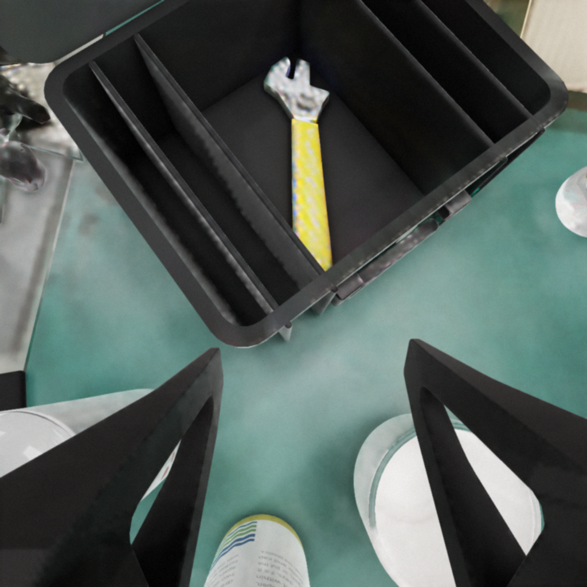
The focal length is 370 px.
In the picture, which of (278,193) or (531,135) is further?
(278,193)

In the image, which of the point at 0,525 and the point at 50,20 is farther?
the point at 50,20

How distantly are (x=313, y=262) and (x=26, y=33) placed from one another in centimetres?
20.8

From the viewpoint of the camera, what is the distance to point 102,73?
0.750ft

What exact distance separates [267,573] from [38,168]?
1.130 feet

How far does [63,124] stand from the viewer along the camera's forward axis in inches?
8.68

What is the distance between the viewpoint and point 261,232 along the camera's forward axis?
28.1 centimetres

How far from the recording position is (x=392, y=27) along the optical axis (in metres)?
0.27

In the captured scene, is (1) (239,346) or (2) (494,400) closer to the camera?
(2) (494,400)

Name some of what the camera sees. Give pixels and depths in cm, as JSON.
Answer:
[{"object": "yellow adjustable wrench", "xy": [304, 189], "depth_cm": 29.9}, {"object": "dark knob", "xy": [23, 177], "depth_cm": 30.3}]

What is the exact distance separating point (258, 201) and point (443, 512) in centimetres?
18.2

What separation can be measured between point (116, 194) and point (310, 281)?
127 mm

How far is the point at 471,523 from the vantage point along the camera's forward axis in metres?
0.08

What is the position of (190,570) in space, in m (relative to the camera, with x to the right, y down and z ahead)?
(-0.025, 0.066, 0.087)

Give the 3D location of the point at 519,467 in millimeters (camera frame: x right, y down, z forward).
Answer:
(38, 29, 61)

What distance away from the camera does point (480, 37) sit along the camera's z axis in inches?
9.91

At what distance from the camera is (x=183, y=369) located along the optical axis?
3.65 inches

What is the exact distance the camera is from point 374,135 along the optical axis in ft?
1.05
